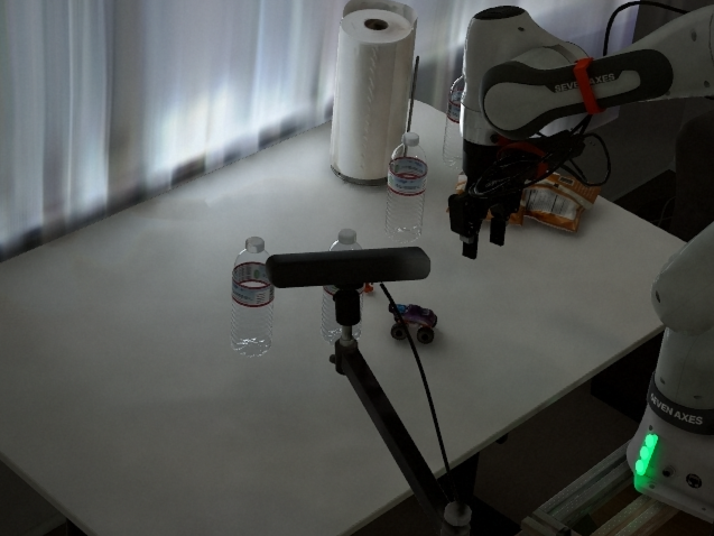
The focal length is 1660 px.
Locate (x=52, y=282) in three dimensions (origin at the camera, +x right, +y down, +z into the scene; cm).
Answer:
(-48.4, 2.2, 262.6)

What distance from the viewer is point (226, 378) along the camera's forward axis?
8.078ft

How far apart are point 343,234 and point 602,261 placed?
0.554m

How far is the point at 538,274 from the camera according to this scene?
108.06 inches

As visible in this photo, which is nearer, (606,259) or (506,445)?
(606,259)

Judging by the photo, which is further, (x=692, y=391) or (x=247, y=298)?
(x=247, y=298)

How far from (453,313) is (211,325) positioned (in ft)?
1.269

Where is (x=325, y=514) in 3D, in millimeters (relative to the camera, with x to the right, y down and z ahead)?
(-42, 333, 2242)

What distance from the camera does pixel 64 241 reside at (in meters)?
2.720

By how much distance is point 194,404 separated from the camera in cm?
240.8

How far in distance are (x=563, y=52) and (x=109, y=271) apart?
2.922 feet

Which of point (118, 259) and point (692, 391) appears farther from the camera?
point (118, 259)

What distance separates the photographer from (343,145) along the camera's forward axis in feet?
9.489

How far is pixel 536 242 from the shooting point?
2821 mm

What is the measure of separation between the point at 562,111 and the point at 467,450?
1.847ft

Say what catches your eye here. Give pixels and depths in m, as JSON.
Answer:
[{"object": "toy monster truck", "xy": [422, 316], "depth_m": 2.554}, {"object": "white paper towel roll", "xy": [369, 103], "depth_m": 2.828}, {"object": "clear water bottle", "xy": [400, 194], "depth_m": 2.726}]

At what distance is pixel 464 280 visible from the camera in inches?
106.81

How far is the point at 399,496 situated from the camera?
228.2 cm
